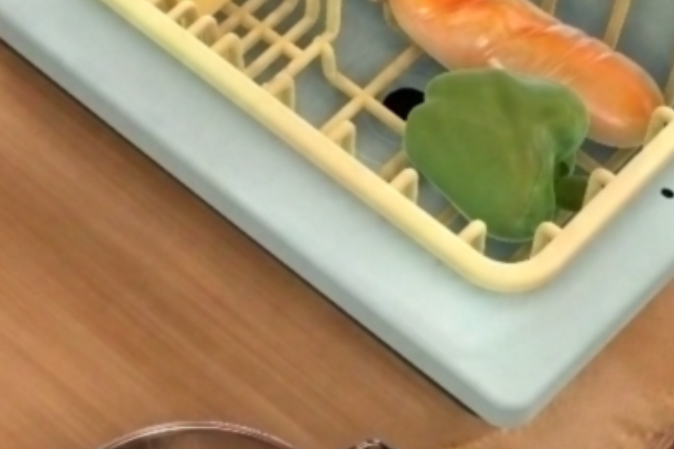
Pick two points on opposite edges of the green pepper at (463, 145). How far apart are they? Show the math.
Actual span: about 5.3 cm
Opposite edges: (404, 132), (573, 170)
Span in the image = sqrt((573 - 404)^2 + (170 - 132)^2) = 173 px
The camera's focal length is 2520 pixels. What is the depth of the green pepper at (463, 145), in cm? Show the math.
Depth = focal length * actual span / span in the image = 2520 * 5.3 / 173 = 77.2 cm
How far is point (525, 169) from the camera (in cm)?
75.2
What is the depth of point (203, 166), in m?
0.737
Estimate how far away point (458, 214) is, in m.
0.792
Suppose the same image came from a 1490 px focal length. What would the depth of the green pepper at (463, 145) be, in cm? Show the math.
Depth = focal length * actual span / span in the image = 1490 * 5.3 / 173 = 45.6 cm
